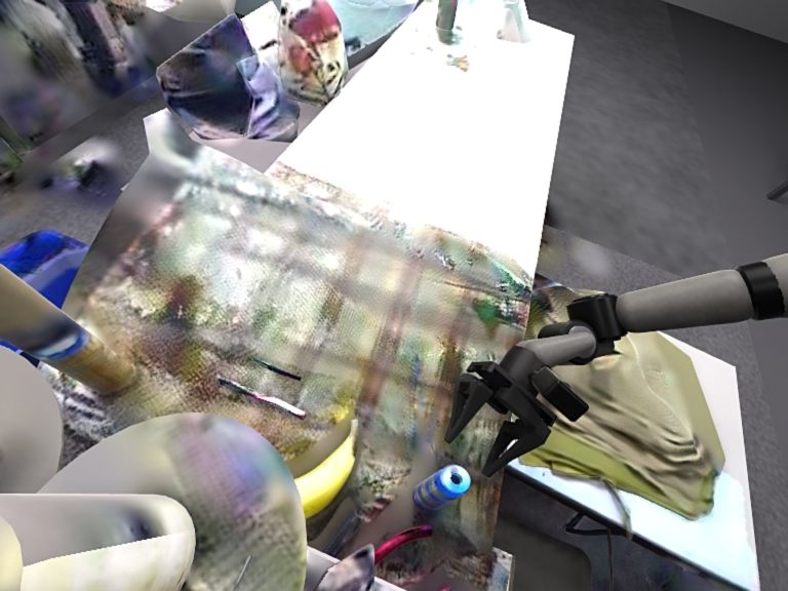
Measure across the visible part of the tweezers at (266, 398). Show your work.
Actual size ≈ 13.2 cm
Edge pixels: (215, 377), (305, 415)
Apparent size = √((305 - 215)² + (415 - 377)²) = 98 px
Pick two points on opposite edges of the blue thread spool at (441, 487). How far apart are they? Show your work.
Actual size ≈ 3.5 cm
Edge pixels: (433, 474), (450, 502)
Apparent size = √((450 - 433)² + (502 - 474)²) = 33 px
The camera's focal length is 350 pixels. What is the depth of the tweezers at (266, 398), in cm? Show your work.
Depth = focal length · actual size / apparent size = 350 · 13.2 / 98 = 47.1 cm
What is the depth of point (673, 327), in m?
0.419
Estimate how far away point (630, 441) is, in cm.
73.9
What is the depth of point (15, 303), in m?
0.279
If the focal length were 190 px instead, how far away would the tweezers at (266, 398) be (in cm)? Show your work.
Depth = focal length · actual size / apparent size = 190 · 13.2 / 98 = 25.6 cm
